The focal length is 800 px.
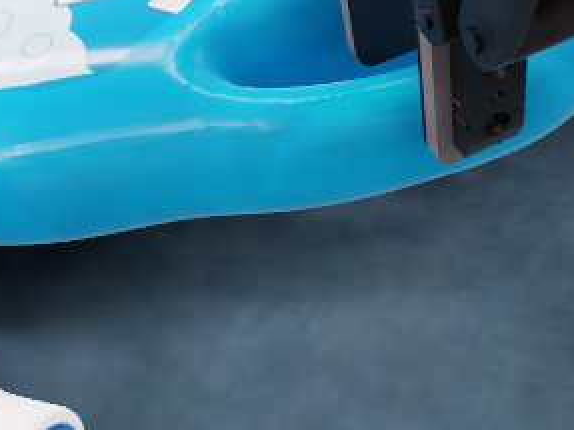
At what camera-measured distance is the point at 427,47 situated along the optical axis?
0.519 ft

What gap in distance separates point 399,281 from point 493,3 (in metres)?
0.11

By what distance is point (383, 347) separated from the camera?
20.3 cm

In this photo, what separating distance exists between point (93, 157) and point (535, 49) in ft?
0.37

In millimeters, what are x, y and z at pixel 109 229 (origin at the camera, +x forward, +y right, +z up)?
(216, -47, -3)

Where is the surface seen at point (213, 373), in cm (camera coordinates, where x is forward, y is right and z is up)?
(20.7, -1.8, -3.9)

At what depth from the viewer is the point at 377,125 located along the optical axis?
19.3 cm

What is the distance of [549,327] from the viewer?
0.20 meters

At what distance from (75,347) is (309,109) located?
0.297 feet

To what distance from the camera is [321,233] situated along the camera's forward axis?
0.23m

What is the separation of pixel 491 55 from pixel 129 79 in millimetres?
101

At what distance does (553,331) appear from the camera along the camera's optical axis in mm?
197

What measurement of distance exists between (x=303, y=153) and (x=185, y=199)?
3.4 centimetres

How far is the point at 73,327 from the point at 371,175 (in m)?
0.09

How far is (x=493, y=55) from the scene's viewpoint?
0.13m

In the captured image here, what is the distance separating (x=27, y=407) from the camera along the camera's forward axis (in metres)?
0.16

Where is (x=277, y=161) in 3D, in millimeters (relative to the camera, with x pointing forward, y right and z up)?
(197, -2, 13)

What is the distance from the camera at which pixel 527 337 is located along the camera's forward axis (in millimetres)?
197
